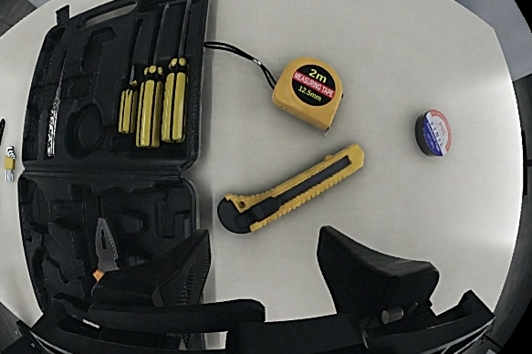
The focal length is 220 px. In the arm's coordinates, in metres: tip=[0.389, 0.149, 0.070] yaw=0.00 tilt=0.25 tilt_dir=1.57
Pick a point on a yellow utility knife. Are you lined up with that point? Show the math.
Yellow utility knife: at (250, 215)
Where the gripper would land: (261, 219)
Gap right in the image ~ -0.009 m
Gap up in the image ~ 0.002 m
Image right, in the arm's axes = (cos(yaw), sin(yaw)) = (cos(0.00), sin(0.00)) = (1.000, 0.000)
Image up, in the arm's axes = (-sin(yaw), cos(yaw)) = (0.000, 1.000)
Move = gap right * image right + gap up * image up = -0.009 * (1.000, 0.000) + 0.002 * (0.000, 1.000) = (-0.009, 0.002) m
Target = tip + move = (0.389, 0.149) + (-0.009, 0.002) = (0.380, 0.151) m
Length of the move = sqrt((-0.009)**2 + 0.002**2) = 0.009 m
Lined up (within 0.02 m)? 0.009 < 0.02, so yes
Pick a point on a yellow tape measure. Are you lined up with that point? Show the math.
Yellow tape measure: at (315, 96)
Where the gripper would land: (261, 219)
Gap right in the image ~ 0.047 m
Gap up in the image ~ 0.105 m
Image right, in the arm's axes = (cos(yaw), sin(yaw)) = (cos(0.00), sin(0.00)) = (1.000, 0.000)
Image up, in the arm's axes = (-sin(yaw), cos(yaw)) = (0.000, 1.000)
Move = gap right * image right + gap up * image up = 0.047 * (1.000, 0.000) + 0.105 * (0.000, 1.000) = (0.047, 0.105) m
Target = tip + move = (0.389, 0.149) + (0.047, 0.105) = (0.436, 0.254) m
Length of the move = sqrt(0.047**2 + 0.105**2) = 0.115 m
Lined up (within 0.02 m)? 0.115 >= 0.02, so no
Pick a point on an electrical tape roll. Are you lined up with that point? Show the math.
Electrical tape roll: at (438, 128)
Where the gripper would land: (261, 219)
Gap right in the image ~ 0.201 m
Gap up in the image ~ 0.086 m
Image right, in the arm's axes = (cos(yaw), sin(yaw)) = (cos(0.00), sin(0.00)) = (1.000, 0.000)
Image up, in the arm's axes = (-sin(yaw), cos(yaw)) = (0.000, 1.000)
Move = gap right * image right + gap up * image up = 0.201 * (1.000, 0.000) + 0.086 * (0.000, 1.000) = (0.201, 0.086) m
Target = tip + move = (0.389, 0.149) + (0.201, 0.086) = (0.590, 0.235) m
Length of the move = sqrt(0.201**2 + 0.086**2) = 0.219 m
Lined up (within 0.02 m)? 0.219 >= 0.02, so no
